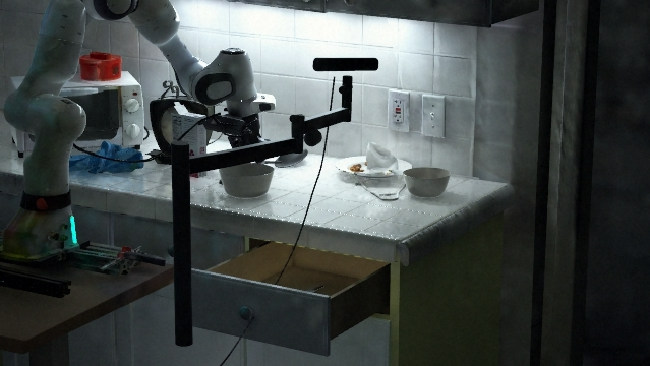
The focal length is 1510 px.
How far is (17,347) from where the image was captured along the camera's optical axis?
333.8 centimetres

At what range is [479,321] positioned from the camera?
404.3 centimetres

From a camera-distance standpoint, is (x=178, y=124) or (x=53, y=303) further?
(x=178, y=124)

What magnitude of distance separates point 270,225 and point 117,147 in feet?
2.258

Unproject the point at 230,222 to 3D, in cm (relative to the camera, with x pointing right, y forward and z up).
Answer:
(-23.6, 377.7, -9.8)

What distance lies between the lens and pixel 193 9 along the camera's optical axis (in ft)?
14.669

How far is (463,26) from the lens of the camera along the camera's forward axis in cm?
402.9

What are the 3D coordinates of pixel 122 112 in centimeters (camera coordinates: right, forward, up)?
(-58.3, 436.2, 20.4)

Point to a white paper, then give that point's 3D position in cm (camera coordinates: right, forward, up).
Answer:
[380,160], at (15.0, 405.9, 6.1)

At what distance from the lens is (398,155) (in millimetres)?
4220

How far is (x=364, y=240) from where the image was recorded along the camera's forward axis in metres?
3.589

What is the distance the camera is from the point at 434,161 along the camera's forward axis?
4.164m

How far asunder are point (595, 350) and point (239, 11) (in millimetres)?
1949

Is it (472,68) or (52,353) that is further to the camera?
(472,68)

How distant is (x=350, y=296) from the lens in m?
3.495

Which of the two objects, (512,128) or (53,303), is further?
(512,128)

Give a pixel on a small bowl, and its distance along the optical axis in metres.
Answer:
(420, 187), 3.900 metres

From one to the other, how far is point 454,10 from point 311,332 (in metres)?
0.888

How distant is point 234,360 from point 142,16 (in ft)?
2.977
